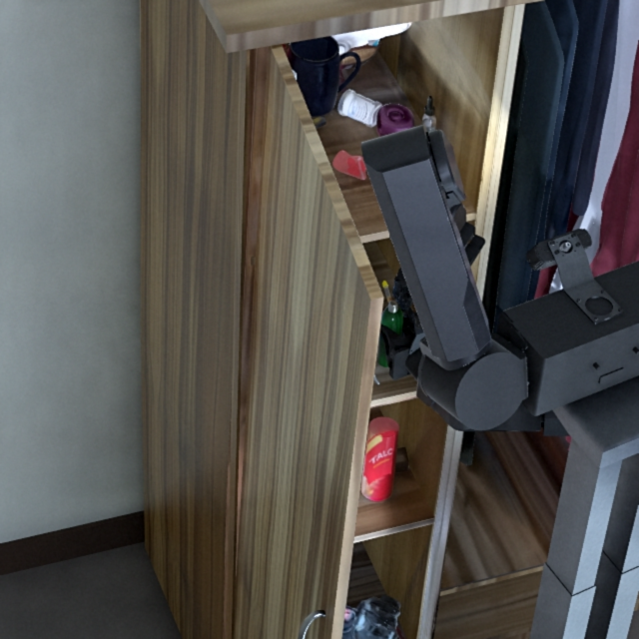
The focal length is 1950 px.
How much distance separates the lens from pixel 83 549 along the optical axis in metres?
4.195

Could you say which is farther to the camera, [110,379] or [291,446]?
[110,379]

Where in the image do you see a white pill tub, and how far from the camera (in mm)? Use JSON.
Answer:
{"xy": [362, 105], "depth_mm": 3260}

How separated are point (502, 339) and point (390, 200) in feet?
1.161

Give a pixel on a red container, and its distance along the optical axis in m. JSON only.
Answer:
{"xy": [375, 454], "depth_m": 3.596}

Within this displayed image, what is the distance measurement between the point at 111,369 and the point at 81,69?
743mm

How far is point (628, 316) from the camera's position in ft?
9.101

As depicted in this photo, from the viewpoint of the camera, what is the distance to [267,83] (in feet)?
9.102

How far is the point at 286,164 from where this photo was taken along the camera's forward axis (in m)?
2.720

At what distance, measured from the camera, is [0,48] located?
3.263m

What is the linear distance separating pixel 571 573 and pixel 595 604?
18.6cm

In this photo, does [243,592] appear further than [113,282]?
No

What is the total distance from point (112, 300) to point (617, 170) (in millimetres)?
1003

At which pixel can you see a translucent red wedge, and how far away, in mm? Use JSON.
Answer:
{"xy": [344, 159], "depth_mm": 3190}

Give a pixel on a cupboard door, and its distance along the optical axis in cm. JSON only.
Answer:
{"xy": [298, 375], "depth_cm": 281.5}

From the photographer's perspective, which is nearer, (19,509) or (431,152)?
(431,152)

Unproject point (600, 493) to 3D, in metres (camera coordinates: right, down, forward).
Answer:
(0.409, 0.254, 2.837)

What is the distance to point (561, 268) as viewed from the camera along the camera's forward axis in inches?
110.25

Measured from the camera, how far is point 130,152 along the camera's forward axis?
3.509 m

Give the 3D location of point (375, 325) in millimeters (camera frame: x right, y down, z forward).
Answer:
(69, 8, 2394)

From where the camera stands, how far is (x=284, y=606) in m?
3.132
